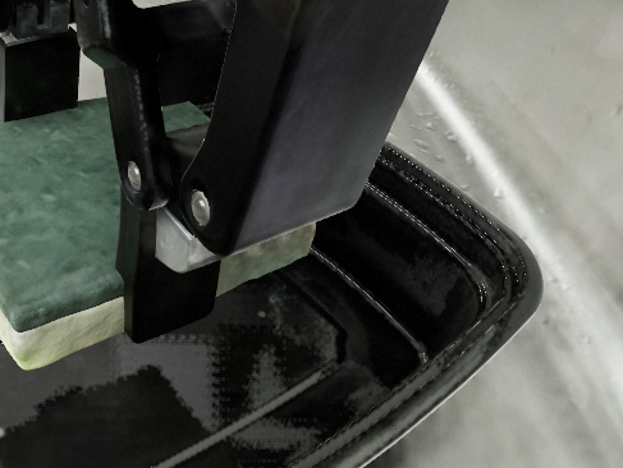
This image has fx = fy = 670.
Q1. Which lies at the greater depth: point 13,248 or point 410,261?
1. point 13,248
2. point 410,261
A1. 2. point 410,261

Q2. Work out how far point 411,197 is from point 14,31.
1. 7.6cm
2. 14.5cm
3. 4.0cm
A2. 2. 14.5cm

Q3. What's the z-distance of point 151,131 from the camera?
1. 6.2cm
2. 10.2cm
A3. 2. 10.2cm

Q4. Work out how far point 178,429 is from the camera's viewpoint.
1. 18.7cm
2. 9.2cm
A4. 1. 18.7cm

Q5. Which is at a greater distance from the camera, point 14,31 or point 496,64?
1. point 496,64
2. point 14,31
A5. 1. point 496,64

